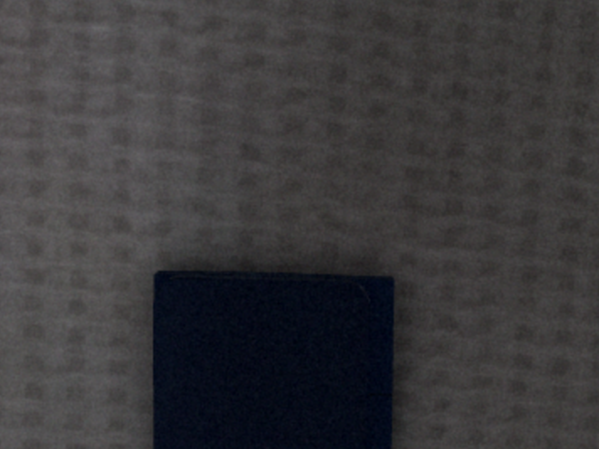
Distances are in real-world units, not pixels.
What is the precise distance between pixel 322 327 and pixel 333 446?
0.111 ft

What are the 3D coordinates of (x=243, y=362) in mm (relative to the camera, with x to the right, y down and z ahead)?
(-15, 37, 205)

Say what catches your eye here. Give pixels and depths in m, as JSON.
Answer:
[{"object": "dark blue block", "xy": [256, 394], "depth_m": 0.206}]

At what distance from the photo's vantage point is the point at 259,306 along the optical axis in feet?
0.666

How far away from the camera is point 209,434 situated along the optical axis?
20.9cm

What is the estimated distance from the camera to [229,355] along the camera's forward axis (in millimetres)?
206

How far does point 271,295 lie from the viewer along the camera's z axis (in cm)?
20.2

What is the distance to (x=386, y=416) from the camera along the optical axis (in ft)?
0.685

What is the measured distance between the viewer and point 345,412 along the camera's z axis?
0.673ft

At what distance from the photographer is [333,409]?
0.205 meters

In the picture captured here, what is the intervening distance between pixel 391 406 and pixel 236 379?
0.043 meters

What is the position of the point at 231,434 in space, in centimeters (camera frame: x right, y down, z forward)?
(-1.8, 5.7, 20.9)

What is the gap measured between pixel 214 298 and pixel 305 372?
3.2 cm

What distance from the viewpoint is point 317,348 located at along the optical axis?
0.667ft
